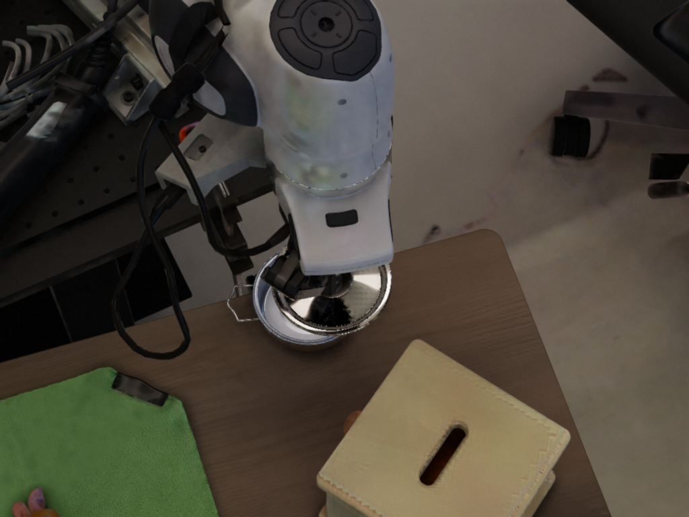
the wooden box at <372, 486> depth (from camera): 1.23 m
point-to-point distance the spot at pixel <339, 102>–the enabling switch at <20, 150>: 0.50 m
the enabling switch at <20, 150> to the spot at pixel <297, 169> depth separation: 0.33 m
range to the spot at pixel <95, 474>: 1.34 m
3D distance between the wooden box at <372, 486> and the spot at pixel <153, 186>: 0.36 m
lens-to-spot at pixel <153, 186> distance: 1.42 m
